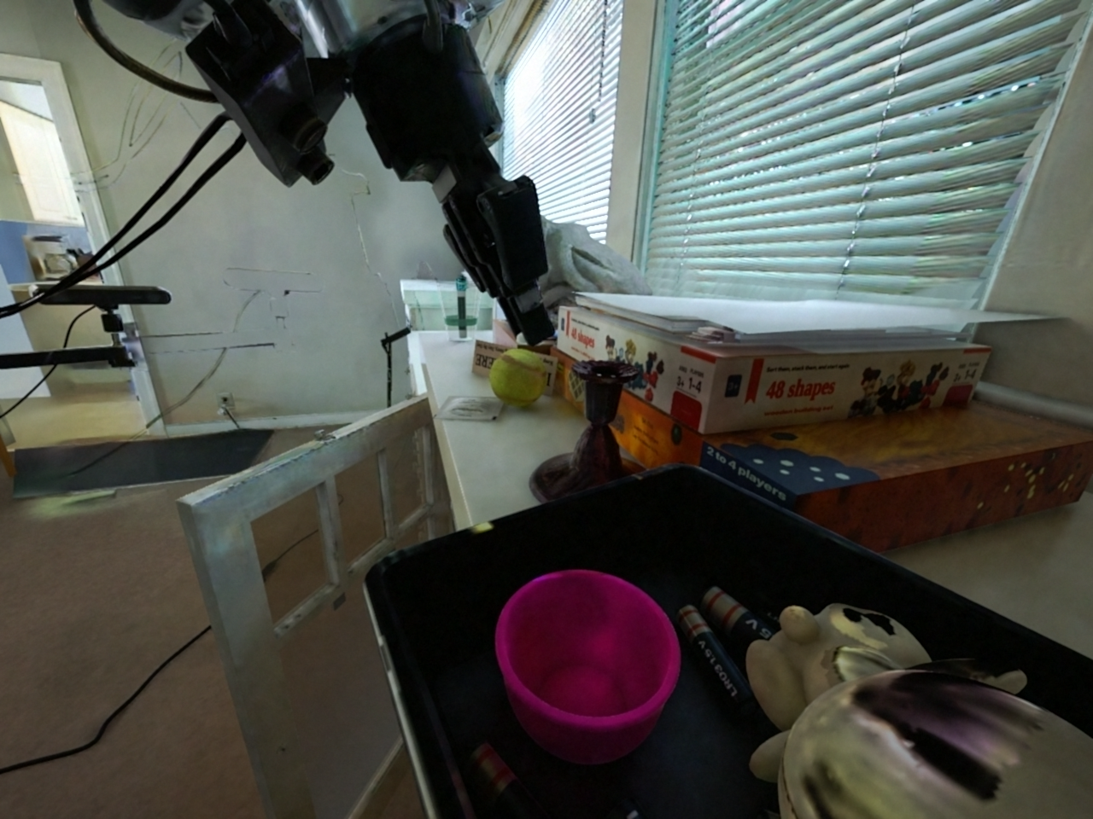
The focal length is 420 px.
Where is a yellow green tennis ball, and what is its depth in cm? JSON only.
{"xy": [511, 385], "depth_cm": 42.7}
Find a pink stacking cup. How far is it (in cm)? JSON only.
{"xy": [579, 705], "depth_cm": 14.6}
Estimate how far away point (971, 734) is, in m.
0.075
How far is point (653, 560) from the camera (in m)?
0.219
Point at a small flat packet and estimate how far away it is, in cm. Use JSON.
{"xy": [493, 406], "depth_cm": 45.3}
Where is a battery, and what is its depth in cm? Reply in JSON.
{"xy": [738, 624], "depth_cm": 17.0}
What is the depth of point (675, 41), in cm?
76.2
